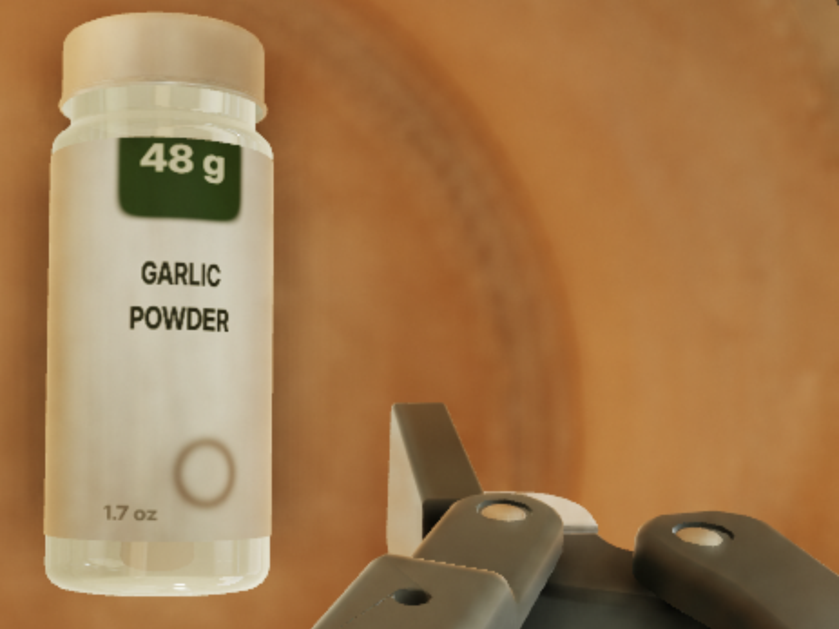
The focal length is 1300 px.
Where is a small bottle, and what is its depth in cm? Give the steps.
Position in the image: (182, 247)
Endpoints: (157, 596), (161, 85)
Apparent span = sqrt((161 - 157)^2 + (596 - 85)^2) = 511 px
True span ≈ 9.2 cm
Distance from the camera = focal length * true span / apparent span = 1300 * 9.2 / 511 = 23.4 cm
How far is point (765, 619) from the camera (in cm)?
10.9
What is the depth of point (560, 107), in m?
0.228
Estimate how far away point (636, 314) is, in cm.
22.8
